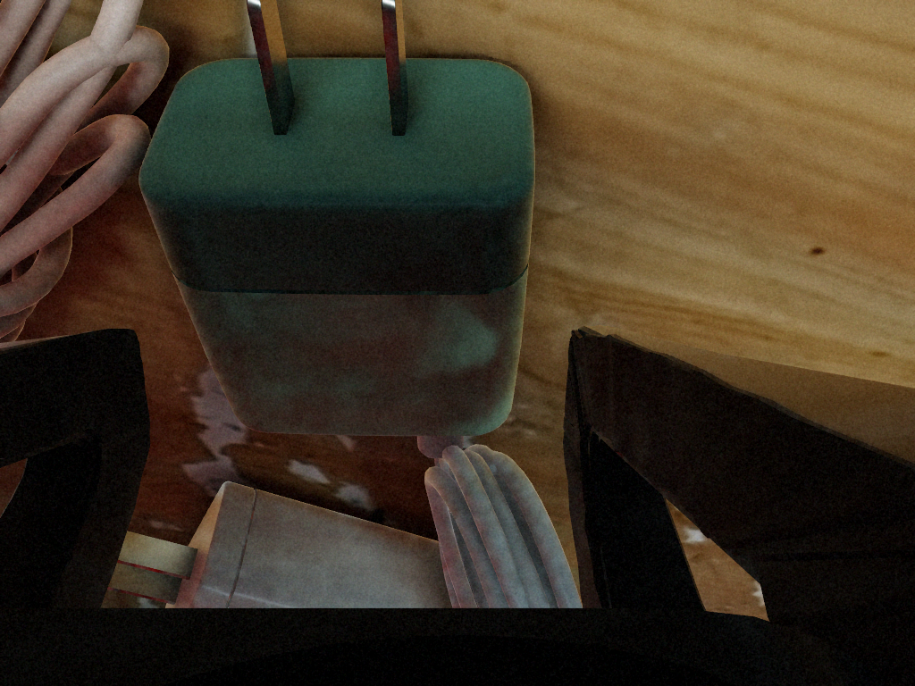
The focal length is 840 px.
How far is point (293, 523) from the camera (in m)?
0.16
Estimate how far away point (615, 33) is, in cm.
10.2
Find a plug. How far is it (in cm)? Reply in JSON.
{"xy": [410, 196], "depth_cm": 8.4}
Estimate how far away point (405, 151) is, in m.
0.09
